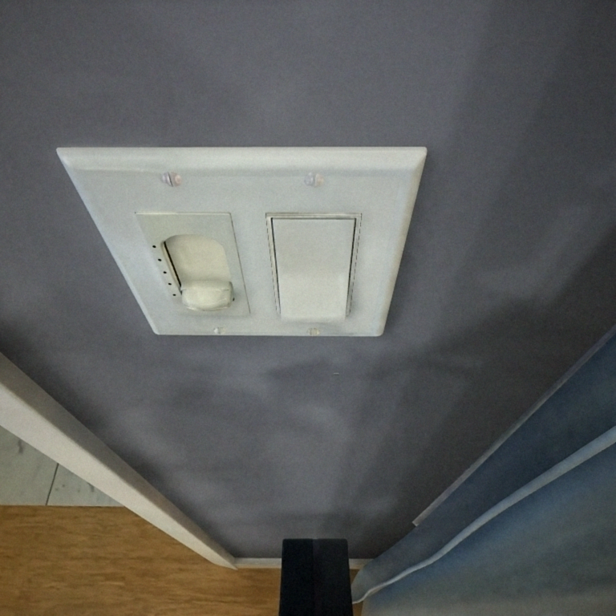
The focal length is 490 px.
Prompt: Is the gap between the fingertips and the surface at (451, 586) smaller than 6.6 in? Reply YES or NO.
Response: NO

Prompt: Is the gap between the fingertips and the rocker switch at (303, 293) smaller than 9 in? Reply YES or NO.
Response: YES

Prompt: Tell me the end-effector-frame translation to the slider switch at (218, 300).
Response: 1.5 in left, 0.7 in up, 4.9 in forward

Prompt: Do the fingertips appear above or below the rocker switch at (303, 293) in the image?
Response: below

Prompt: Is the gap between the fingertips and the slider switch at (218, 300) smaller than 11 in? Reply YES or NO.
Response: YES

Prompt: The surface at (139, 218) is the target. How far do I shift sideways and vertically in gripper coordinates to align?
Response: 2.4 in left, 2.2 in up

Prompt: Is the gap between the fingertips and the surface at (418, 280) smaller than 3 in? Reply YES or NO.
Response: NO

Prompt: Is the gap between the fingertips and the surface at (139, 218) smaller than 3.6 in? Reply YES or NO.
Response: NO

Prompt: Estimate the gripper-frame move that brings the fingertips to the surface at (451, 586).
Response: 4.4 in right, 9.9 in down, 9.1 in forward

